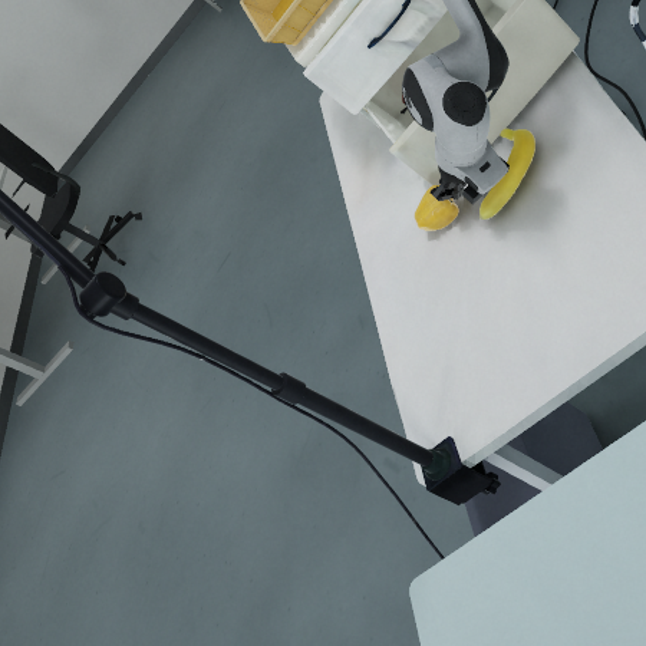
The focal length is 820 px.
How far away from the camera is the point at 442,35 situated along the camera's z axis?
5.969 ft

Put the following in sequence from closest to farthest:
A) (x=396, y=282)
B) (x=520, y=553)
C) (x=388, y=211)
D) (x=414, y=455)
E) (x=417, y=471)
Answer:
(x=520, y=553) → (x=414, y=455) → (x=417, y=471) → (x=396, y=282) → (x=388, y=211)

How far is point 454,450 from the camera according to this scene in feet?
4.273

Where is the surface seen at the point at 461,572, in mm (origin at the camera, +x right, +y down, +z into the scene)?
(203, 364, 1186)

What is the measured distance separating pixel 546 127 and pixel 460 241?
0.266 metres

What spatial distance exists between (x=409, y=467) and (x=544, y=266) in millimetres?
1271

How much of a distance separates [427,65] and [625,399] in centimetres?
108.7

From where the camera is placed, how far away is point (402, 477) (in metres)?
2.489

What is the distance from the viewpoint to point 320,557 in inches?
102.97

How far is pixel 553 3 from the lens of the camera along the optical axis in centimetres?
300.2

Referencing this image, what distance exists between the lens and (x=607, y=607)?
986mm

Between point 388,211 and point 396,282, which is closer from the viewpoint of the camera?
point 396,282

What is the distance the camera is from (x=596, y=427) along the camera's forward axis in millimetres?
2025

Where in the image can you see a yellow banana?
(520, 164)

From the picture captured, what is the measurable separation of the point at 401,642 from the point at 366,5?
5.295 ft

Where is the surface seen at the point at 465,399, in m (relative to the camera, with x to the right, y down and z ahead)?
(0.237, 0.127, 1.340)

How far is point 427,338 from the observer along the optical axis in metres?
1.489

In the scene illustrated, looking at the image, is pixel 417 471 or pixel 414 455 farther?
pixel 417 471
